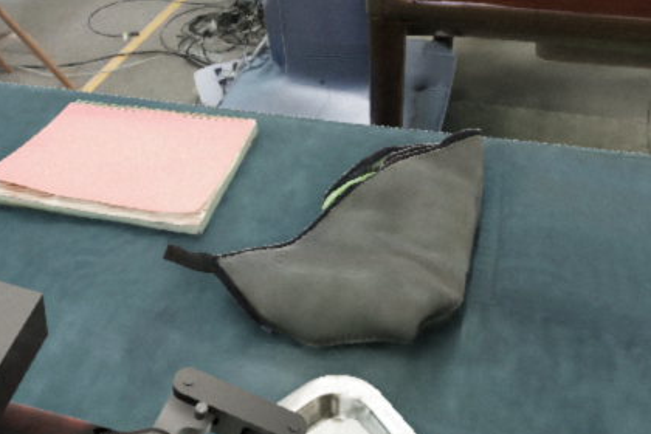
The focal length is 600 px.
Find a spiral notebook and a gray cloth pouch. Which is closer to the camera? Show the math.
Spiral notebook: at (177, 161), depth ≈ 55.8 cm
Gray cloth pouch: at (388, 284), depth ≈ 40.3 cm
Depths: 40.3 < 55.8
Closer: gray cloth pouch
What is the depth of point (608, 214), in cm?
50.3
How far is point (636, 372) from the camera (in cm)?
39.9
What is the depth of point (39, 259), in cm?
49.8
